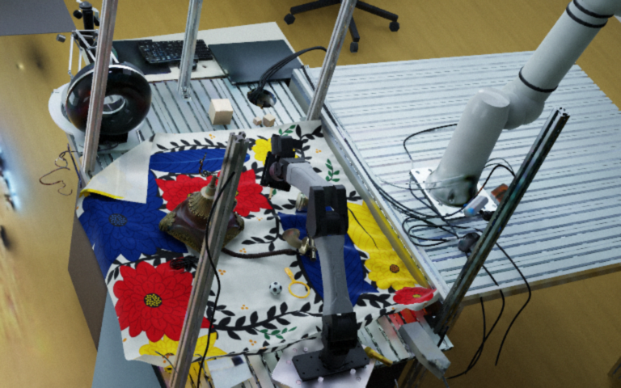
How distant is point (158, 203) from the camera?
276.6 centimetres

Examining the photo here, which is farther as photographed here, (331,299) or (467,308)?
(467,308)

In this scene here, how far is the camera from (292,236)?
2.733 meters

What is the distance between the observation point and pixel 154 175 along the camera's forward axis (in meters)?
2.847

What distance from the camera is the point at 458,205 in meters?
2.941

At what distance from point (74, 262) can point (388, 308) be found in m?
1.201

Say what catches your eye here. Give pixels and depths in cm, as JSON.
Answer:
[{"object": "long grey block", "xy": [422, 339], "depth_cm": 260.2}, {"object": "large wooden block", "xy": [222, 112], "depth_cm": 305.5}, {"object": "black keyboard", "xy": [153, 57], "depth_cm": 321.7}]

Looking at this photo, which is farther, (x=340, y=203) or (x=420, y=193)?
(x=420, y=193)

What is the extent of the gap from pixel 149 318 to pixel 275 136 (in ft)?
2.095

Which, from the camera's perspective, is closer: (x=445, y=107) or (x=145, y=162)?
(x=145, y=162)

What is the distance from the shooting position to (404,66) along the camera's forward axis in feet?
11.361

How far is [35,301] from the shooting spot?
3.345 metres

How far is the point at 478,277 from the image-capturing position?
2.769 metres

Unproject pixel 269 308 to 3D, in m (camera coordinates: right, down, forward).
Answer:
(-0.109, 0.305, 2.584)

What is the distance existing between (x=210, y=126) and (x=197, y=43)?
1.370ft

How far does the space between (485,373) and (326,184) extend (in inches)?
58.44

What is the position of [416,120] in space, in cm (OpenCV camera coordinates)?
(35.6, -24.7, 324.8)

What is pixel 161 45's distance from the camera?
129.42 inches
